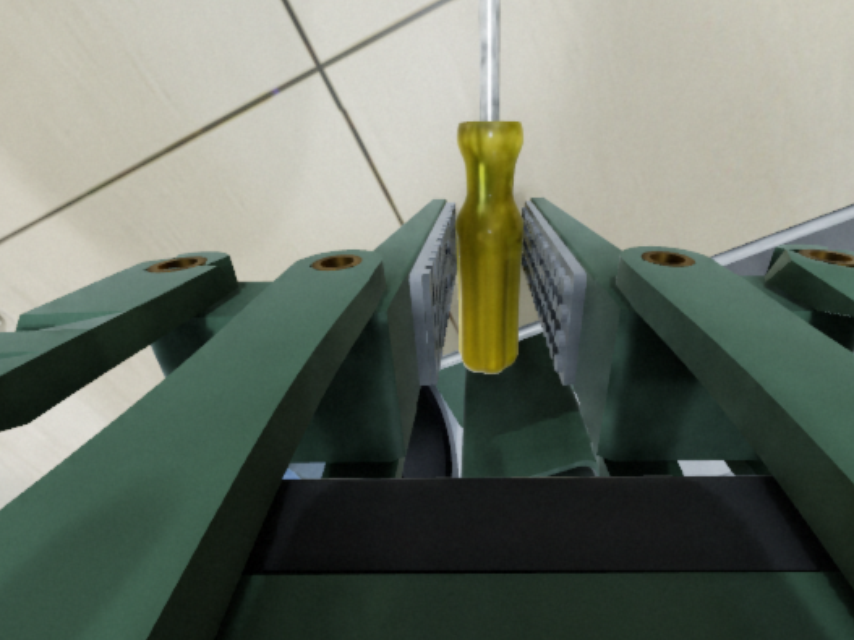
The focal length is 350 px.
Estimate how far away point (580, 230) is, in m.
0.07
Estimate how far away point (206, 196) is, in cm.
18.3
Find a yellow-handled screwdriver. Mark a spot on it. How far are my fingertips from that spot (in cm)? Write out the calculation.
Where the fingertips would meet: pixel (489, 234), depth ~ 11.8 cm
Yellow-handled screwdriver: pixel (480, 263), depth ~ 10.9 cm
Ahead = object depth - fingertip depth = 10.9 - 11.8 = -0.9 cm
Right of the fingertips ~ -0.3 cm
Down from the fingertips ~ 1.0 cm
Total distance = sqrt(ahead**2 + right**2 + down**2) = sqrt((-0.9)**2 + (-0.3)**2 + 1.0**2) = 1.4 cm
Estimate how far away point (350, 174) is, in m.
0.18
